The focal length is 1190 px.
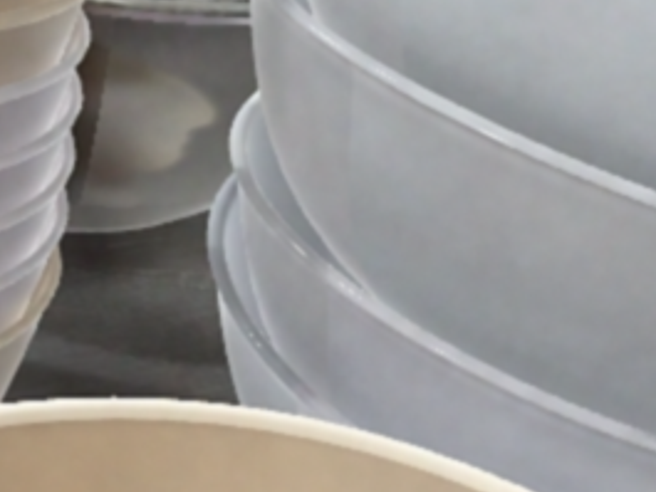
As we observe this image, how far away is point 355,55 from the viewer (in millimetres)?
161

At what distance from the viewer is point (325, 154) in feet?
0.579

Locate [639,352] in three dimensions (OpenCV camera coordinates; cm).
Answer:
(4.0, 1.4, 15.6)

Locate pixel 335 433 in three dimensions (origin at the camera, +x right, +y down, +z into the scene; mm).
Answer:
(1, 14, 91)

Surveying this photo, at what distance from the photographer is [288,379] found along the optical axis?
185 mm

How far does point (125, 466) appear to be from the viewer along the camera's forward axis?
0.291 feet

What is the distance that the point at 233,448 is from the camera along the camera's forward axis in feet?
0.296

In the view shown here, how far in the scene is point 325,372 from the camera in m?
0.191

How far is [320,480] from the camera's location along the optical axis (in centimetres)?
9.1

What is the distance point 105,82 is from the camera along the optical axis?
274 millimetres

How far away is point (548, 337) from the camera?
16.2 centimetres

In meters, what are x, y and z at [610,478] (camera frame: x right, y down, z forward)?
(0.038, 0.032, 0.163)
